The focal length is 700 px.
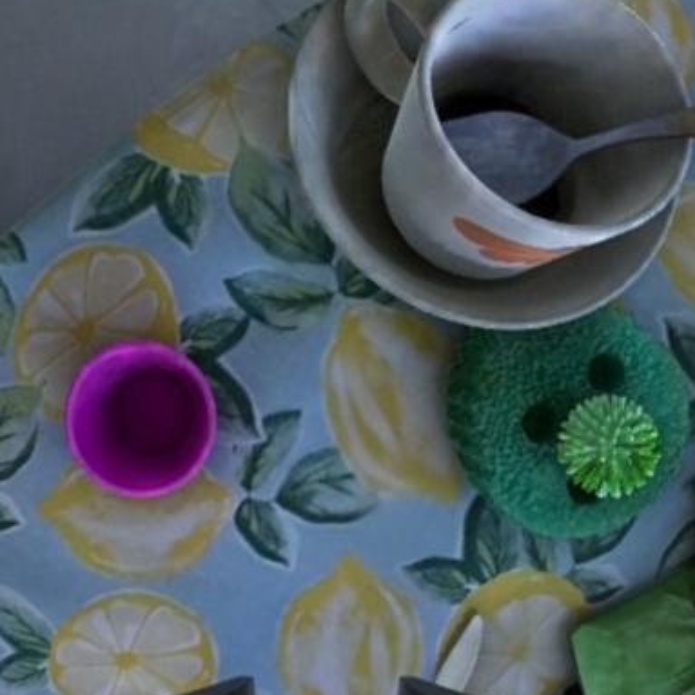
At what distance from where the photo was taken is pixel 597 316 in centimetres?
26.2

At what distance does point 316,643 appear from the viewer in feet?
0.946

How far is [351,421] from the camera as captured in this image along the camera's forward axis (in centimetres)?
29.1

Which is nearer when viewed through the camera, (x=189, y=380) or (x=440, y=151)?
(x=440, y=151)

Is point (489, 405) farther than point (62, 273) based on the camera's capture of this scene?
No

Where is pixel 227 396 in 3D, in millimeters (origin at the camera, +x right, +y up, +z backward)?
(-50, -20, -286)

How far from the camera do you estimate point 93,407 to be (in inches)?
10.53

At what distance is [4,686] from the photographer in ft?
0.903

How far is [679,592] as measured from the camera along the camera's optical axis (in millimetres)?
293

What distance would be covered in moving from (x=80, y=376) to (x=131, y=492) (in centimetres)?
4.8

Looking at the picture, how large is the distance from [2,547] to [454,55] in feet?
0.897

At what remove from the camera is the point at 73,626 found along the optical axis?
10.95 inches

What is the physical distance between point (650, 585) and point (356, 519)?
0.149m

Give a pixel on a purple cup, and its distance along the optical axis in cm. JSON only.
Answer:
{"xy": [111, 403], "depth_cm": 27.9}

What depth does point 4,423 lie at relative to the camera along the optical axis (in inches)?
10.99

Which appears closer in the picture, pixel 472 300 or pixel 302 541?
pixel 472 300

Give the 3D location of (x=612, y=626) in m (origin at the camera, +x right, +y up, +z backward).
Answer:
(0.125, -0.126, -0.289)

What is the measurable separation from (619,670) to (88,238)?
1.007ft
